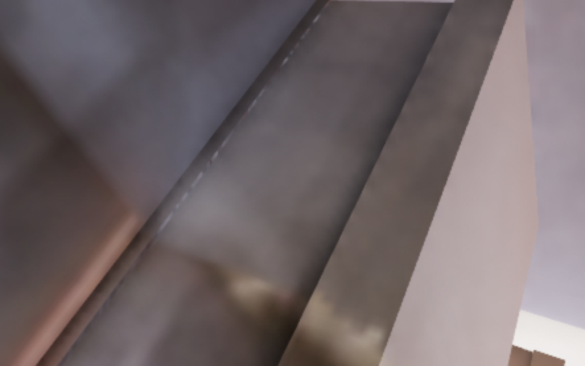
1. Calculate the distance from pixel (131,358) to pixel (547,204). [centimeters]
Roughly 77.4 centimeters
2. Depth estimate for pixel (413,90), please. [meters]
Roughly 0.215 meters
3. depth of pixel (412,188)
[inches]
Roughly 7.0 inches
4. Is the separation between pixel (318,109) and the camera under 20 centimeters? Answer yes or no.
No
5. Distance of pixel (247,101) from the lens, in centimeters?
Roughly 25.3 centimeters
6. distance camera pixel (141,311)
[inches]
Roughly 7.4 inches
